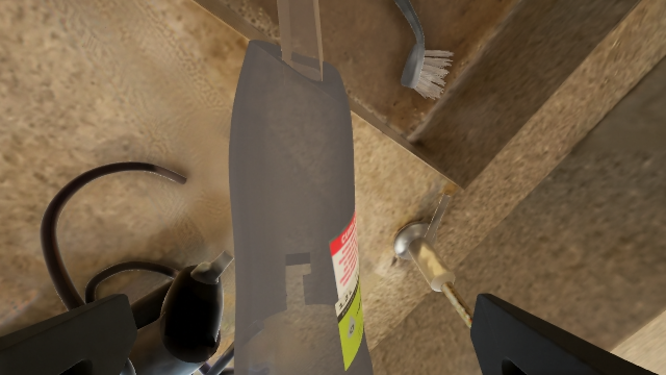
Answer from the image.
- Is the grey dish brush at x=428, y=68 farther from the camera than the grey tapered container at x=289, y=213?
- Yes
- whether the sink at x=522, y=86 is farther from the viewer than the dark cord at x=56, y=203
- Yes
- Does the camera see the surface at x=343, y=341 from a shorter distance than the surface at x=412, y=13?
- Yes
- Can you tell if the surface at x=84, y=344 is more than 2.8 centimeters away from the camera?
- Yes
